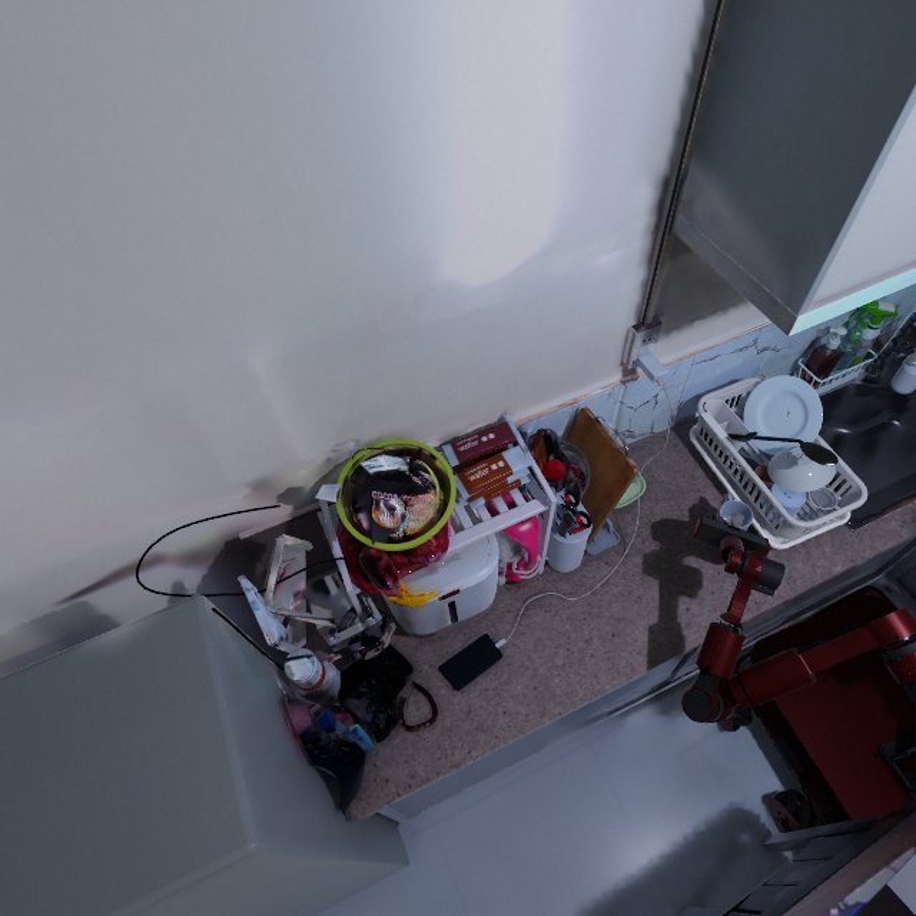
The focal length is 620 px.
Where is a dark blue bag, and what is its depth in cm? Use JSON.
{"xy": [331, 759], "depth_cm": 123.7}
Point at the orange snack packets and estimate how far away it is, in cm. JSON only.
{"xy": [498, 465], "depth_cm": 131.7}
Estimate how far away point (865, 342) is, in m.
1.779
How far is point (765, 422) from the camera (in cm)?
170.1
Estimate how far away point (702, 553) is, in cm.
161.1
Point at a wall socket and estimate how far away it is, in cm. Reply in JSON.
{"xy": [644, 334], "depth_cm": 140.7}
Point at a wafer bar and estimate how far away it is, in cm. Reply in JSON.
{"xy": [478, 440], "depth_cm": 138.5}
